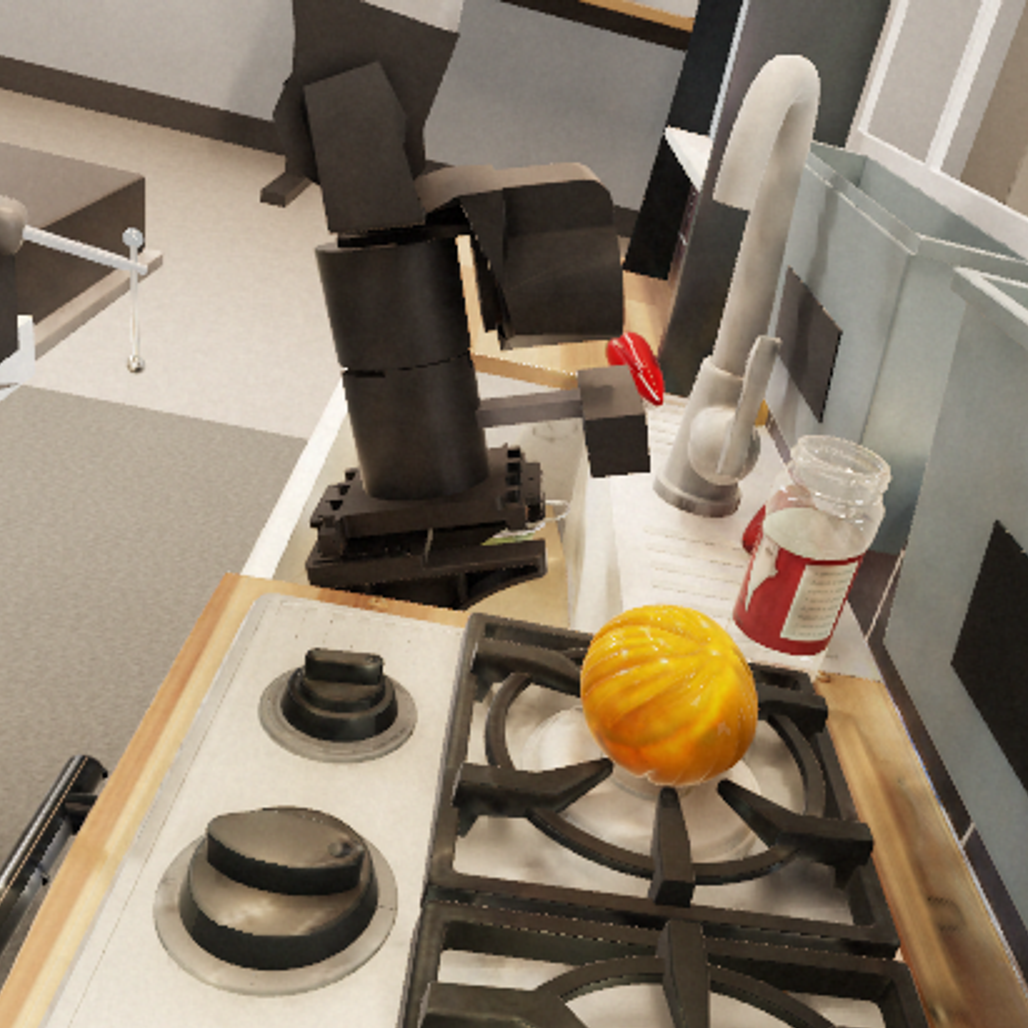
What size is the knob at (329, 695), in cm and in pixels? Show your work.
Real span ≈ 3.4 cm
Edge pixels: (280, 695), (395, 695)
Span in the image = 395 - 280 = 115 px
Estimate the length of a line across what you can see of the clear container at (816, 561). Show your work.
Real span ≈ 4.1 cm
Edge pixels: (758, 538), (857, 571)
Span in the image = √((857 - 758)² + (571 - 538)²) = 104 px
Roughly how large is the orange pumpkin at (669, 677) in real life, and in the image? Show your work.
Real span ≈ 5.5 cm
Edge pixels: (669, 605), (669, 784)
Span in the image = 784 - 605 = 179 px
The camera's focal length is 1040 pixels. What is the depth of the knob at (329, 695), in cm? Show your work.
Depth = focal length · real span / span in the image = 1040 · 3.4 / 115 = 30.7 cm
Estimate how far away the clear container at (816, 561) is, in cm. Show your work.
Depth = focal length · real span / span in the image = 1040 · 4.1 / 104 = 41.0 cm
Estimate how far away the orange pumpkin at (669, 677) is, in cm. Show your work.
Depth = focal length · real span / span in the image = 1040 · 5.5 / 179 = 32.0 cm
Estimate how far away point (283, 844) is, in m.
0.254
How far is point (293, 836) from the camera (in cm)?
25.7
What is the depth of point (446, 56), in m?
0.364
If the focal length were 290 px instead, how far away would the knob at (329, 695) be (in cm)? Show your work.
Depth = focal length · real span / span in the image = 290 · 3.4 / 115 = 8.6 cm
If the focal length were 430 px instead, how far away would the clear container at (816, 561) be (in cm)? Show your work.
Depth = focal length · real span / span in the image = 430 · 4.1 / 104 = 17.0 cm
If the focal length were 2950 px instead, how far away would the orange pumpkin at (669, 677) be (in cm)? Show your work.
Depth = focal length · real span / span in the image = 2950 · 5.5 / 179 = 90.6 cm
